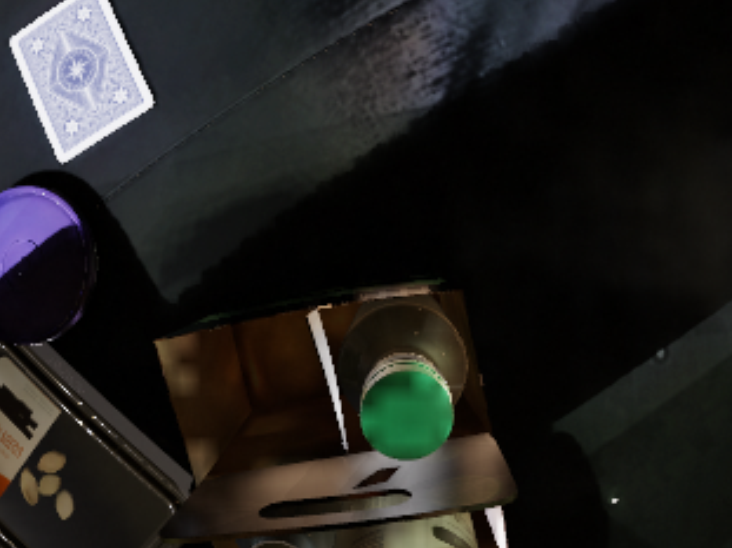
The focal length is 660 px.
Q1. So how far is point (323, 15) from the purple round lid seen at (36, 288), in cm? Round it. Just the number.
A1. 21

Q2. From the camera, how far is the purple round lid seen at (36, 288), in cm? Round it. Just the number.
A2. 34

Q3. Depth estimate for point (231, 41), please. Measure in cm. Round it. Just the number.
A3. 33

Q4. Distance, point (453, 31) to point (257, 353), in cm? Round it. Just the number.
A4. 20

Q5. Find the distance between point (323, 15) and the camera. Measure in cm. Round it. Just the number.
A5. 33

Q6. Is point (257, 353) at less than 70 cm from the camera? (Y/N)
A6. Y

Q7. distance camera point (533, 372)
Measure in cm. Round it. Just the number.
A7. 34

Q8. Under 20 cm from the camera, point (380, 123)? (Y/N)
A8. N

